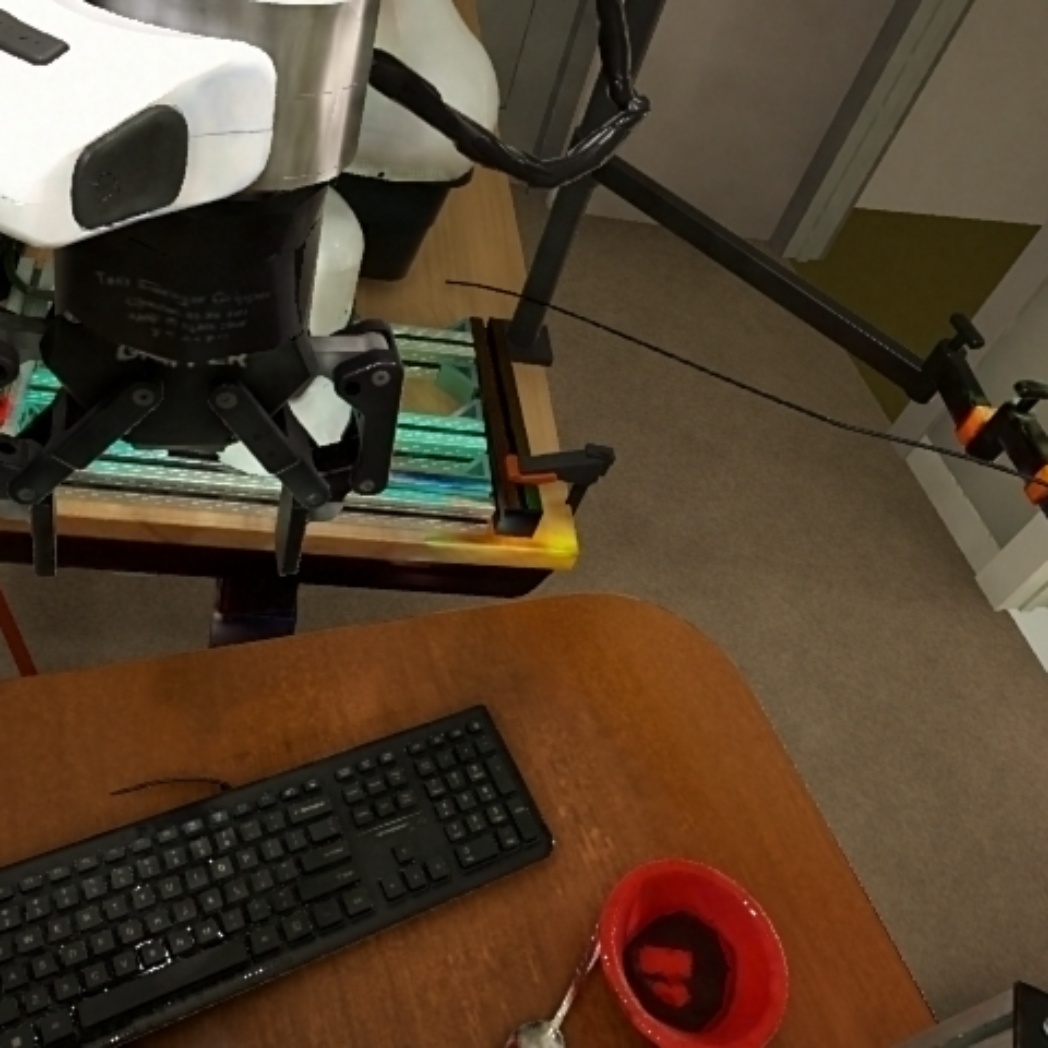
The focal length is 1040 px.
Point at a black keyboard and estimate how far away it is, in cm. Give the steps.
Position in the image: (7, 933)
Endpoints: (190, 801), (257, 985)
Size in the image = sqrt((257 - 190)^2 + (985 - 801)^2) = 196 px
Real size: about 14.1 cm
Depth = focal length * real size / size in the image = 1040 * 14.1 / 196 = 74.8 cm
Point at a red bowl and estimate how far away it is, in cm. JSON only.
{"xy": [693, 950], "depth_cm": 82.2}
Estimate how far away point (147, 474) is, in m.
0.898
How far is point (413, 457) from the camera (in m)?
1.022
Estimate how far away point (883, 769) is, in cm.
195.5
